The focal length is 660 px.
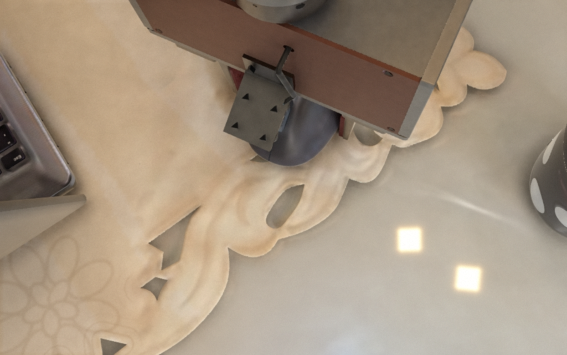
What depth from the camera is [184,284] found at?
419 millimetres

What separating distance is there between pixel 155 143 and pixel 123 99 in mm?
39

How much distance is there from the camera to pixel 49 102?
0.45 m

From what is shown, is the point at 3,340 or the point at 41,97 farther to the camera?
the point at 41,97

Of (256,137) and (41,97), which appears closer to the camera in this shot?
(256,137)

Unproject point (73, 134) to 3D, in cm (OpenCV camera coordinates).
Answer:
(-14.1, -2.9, 44.5)

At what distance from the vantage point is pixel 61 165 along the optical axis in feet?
1.38

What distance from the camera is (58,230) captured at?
0.43 metres

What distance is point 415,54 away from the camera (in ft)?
0.86

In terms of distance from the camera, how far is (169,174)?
0.43 metres

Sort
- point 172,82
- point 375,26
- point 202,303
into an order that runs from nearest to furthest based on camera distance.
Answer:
point 375,26 < point 202,303 < point 172,82

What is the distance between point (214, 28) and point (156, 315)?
196 millimetres

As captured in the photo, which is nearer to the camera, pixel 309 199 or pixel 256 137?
pixel 256 137

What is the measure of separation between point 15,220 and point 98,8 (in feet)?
0.70

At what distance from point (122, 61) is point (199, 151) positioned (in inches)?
3.36

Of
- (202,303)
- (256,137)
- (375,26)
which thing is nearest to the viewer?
(375,26)

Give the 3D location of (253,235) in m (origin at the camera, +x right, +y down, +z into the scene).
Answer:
(-0.019, 0.037, 0.423)

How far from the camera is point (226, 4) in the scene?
272 millimetres

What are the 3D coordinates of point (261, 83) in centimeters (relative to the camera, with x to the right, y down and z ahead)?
(-1.1, -4.8, 33.6)

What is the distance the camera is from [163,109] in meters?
0.44

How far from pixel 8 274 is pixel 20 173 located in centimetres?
6.6

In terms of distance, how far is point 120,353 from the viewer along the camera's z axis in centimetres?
41.2

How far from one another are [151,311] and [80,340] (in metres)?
0.05
